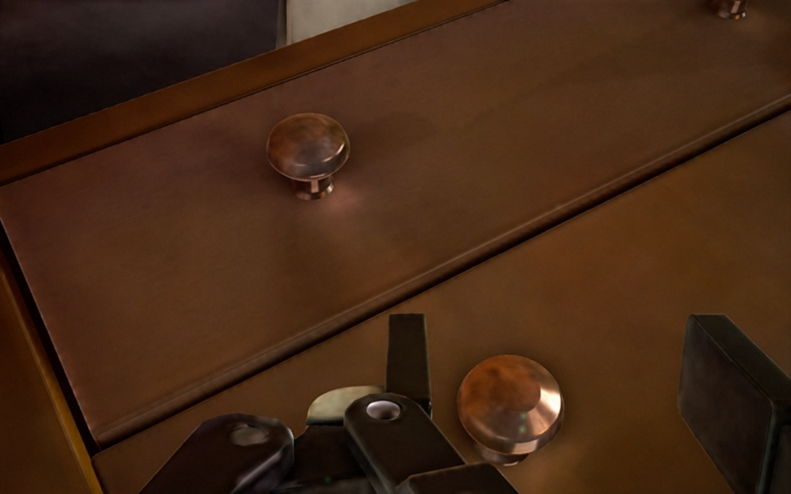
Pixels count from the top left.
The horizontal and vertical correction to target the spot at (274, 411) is 62 millimetres left and 36 millimetres down.
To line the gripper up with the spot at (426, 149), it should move 20 millimetres left and 17 millimetres up.
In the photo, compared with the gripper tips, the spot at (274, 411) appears lower.
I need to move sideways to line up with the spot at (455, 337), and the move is 14 millimetres left.
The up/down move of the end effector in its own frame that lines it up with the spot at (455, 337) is 24 millimetres down.
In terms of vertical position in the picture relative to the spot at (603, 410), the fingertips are further up.
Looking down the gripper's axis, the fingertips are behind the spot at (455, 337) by 59 millimetres.
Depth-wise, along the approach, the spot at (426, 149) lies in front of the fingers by 121 millimetres.
